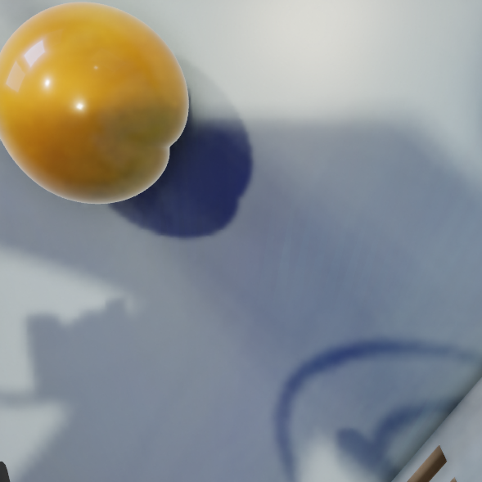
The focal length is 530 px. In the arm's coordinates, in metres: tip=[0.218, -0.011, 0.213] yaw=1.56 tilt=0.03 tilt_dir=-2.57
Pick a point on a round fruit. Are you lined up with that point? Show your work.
Round fruit: at (68, 72)
Going straight down, the gripper lands at: (261, 269)
Gap right in the picture ~ -0.051 m
Gap up in the picture ~ 0.073 m
Picture right, in the arm's axes = (cos(yaw), sin(yaw)) = (cos(1.56), sin(1.56)) = (0.011, 1.000)
Picture up, in the arm's axes = (-sin(yaw), cos(yaw)) = (-1.000, 0.011)
Move = gap right * picture right + gap up * picture up = -0.051 * (0.011, 1.000) + 0.073 * (-1.000, 0.011) = (-0.074, -0.050) m
Goal = tip + move = (0.218, -0.011) + (-0.074, -0.050) = (0.144, -0.061) m
Length of the move = sqrt((-0.074)**2 + (-0.050)**2) = 0.089 m
Lined up (within 0.02 m)? 0.089 >= 0.02, so no
